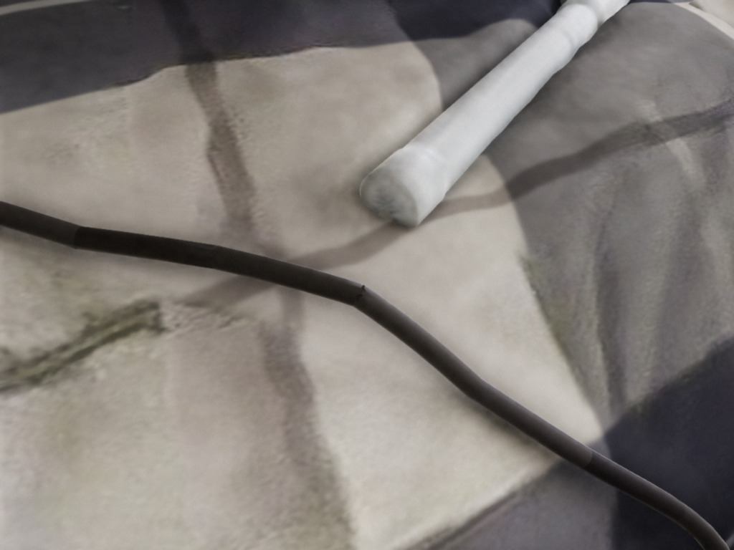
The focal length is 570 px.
Input: which one is more distant the surface at (649, 375) or the surface at (497, 15)
Answer in a sentence.
Output: Looking at the surface at (649, 375) and the surface at (497, 15), the one further back is the surface at (497, 15).
Input: camera to the surface at (542, 497) distance pls
(Unit: cm) Answer in a sentence.
Output: The picture puts the surface at (542, 497) at a depth of 14.9 centimeters.
Input: what depth is the surface at (5, 418) at
(Unit: cm) Answer in a sentence.
Output: Looking through the camera, the surface at (5, 418) is about 12.2 centimeters away.
Input: How far back from the lens is the surface at (75, 13)? (Unit: cm) Answer in a sentence.
Output: The camera sees the surface at (75, 13) at a depth of 19.6 centimeters.
